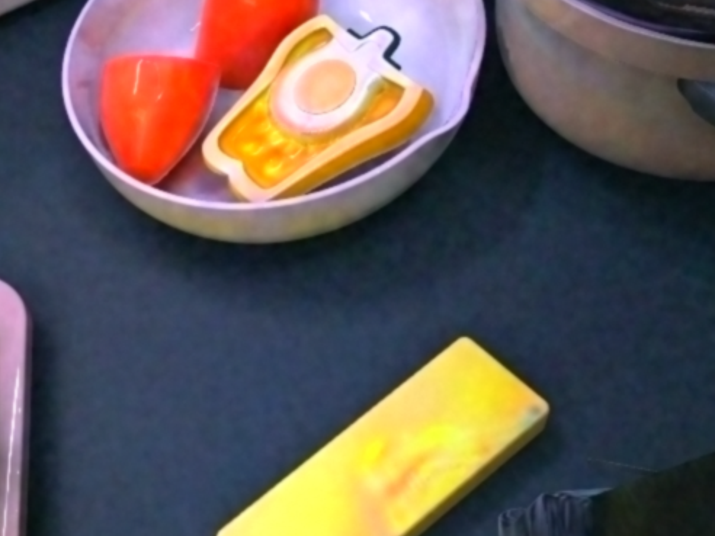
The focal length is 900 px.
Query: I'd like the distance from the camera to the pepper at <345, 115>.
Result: 23.9 cm.
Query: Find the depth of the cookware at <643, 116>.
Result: 22.6 cm.
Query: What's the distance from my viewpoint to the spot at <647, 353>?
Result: 22.6 cm.
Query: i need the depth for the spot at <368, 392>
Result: 22.5 cm.
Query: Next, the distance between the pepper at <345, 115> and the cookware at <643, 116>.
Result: 7.1 cm.
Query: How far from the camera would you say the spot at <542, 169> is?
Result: 25.8 cm.
